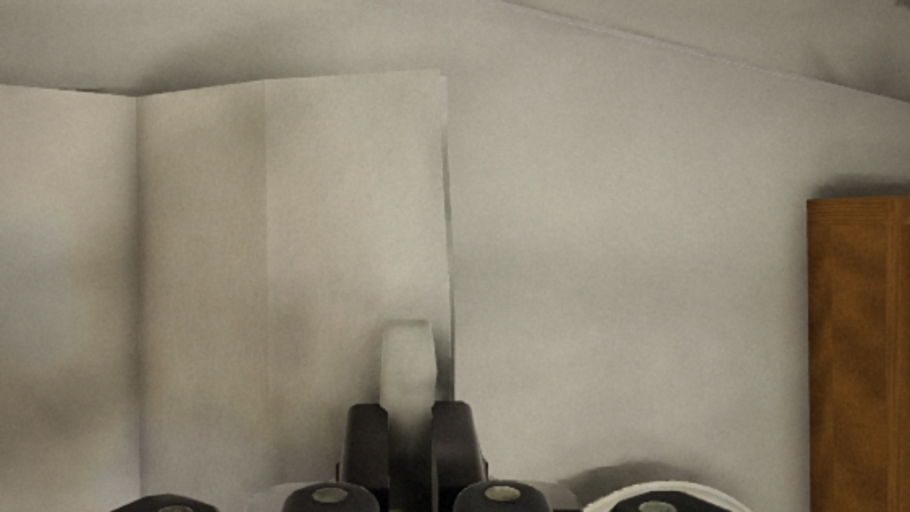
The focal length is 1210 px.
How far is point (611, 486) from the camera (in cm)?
31.1
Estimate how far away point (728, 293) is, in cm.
33.8
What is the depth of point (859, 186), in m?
0.375
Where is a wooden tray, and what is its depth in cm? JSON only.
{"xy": [857, 498], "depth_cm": 35.0}
